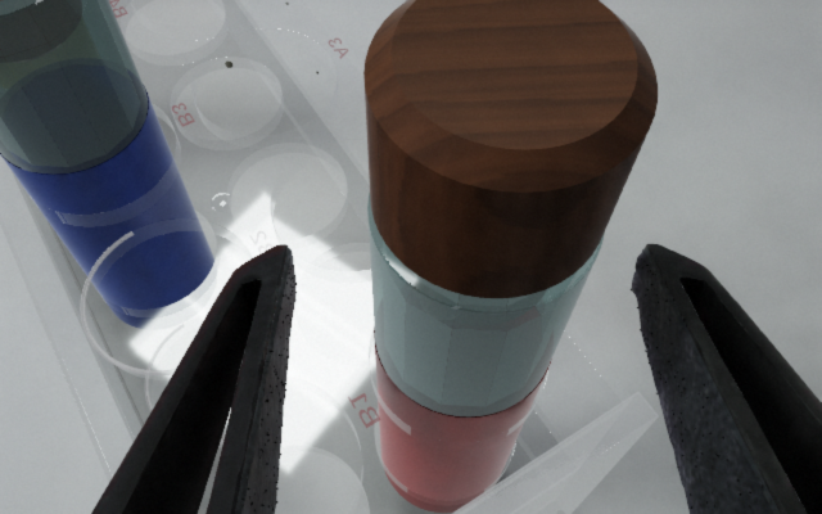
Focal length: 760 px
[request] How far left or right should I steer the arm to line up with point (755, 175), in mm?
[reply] 99 millimetres right
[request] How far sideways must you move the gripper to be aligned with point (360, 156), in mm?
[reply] 26 millimetres left
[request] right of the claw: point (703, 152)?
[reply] yes
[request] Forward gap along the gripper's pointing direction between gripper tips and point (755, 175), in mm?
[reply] 109 millimetres
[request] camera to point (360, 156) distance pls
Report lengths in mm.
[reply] 241 millimetres
